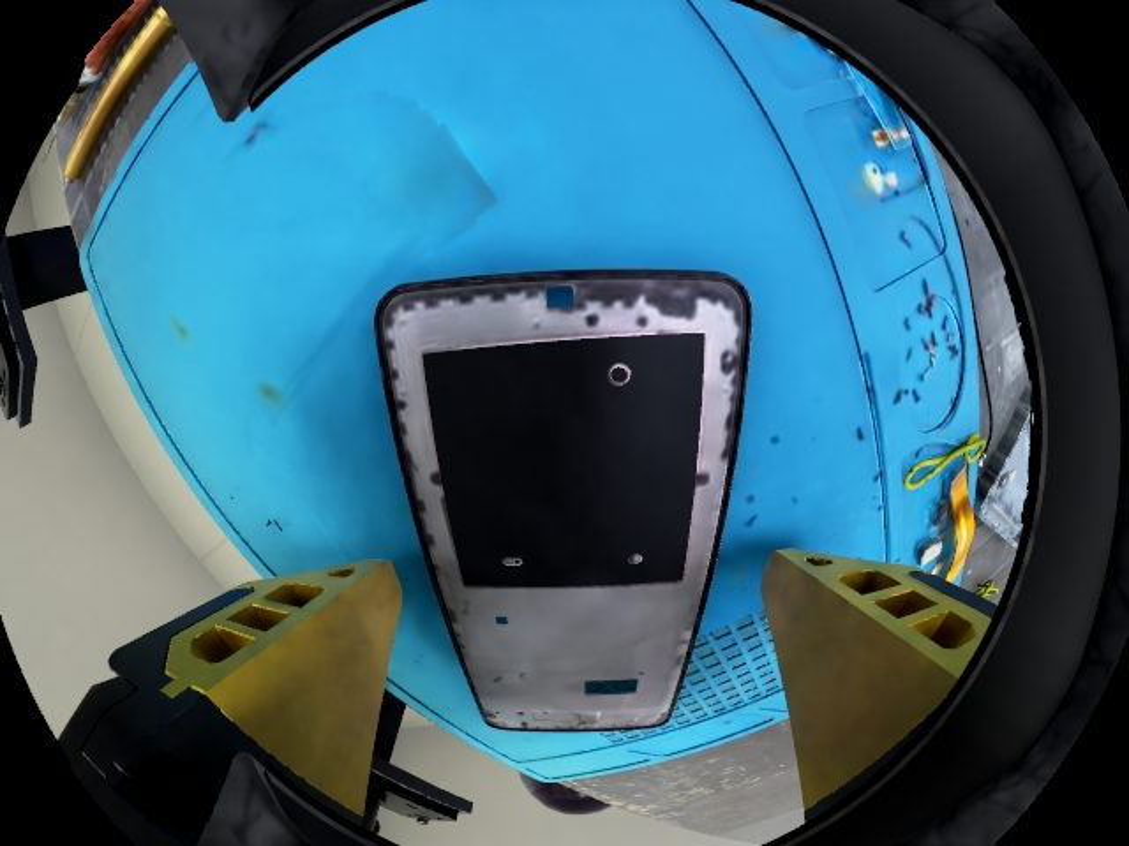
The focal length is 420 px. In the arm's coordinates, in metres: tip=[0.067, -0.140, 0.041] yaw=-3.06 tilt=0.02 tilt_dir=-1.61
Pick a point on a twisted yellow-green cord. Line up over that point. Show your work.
Twisted yellow-green cord: pixel (946, 457)
Going straight down, the gripper lands at: (580, 569)
Error right in the picture ≈ 0.112 m
Error up in the picture ≈ 0.024 m
Picture right, in the arm's axes = (cos(yaw), sin(yaw)) = (cos(-3.06), sin(-3.06)) = (-0.997, -0.082)
Picture up, in the arm's axes = (-sin(yaw), cos(yaw)) = (0.082, -0.997)
Move = error right × picture right + error up × picture up = 0.112 × (-0.997, -0.082) + 0.024 × (0.082, -0.997) = (-0.110, -0.033) m
Target = tip + move = (0.067, -0.140) + (-0.110, -0.033) = (-0.043, -0.173) m
Length of the move = √((-0.110)² + (-0.033)²) = 0.115 m
Lined up already (within 0.02 m)? 0.115 ≥ 0.02, so no
